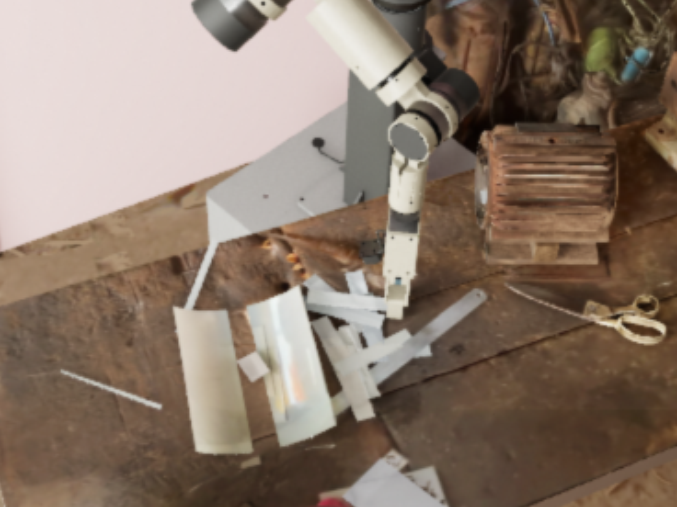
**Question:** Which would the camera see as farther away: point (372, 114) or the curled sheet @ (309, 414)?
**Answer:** point (372, 114)

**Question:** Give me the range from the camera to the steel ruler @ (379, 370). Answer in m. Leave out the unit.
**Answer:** 1.75

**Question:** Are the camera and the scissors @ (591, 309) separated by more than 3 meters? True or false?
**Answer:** False

